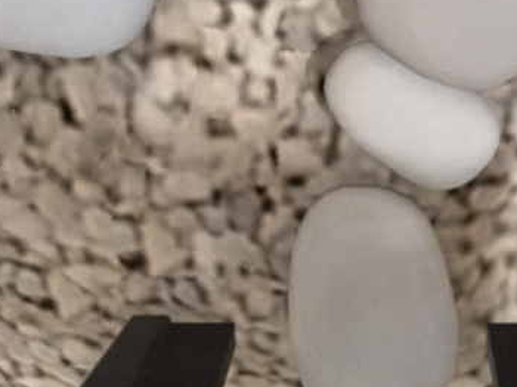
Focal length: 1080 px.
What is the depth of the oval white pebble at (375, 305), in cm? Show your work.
True span ≈ 2.1 cm
Edges: (288, 305), (454, 305)
Apparent span = 454 − 288 = 166 px
Depth = focal length × true span / apparent span = 1080 × 2.1 / 166 = 13.7 cm
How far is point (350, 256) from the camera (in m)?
0.129
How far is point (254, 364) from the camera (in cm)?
15.0
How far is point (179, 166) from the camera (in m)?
0.136
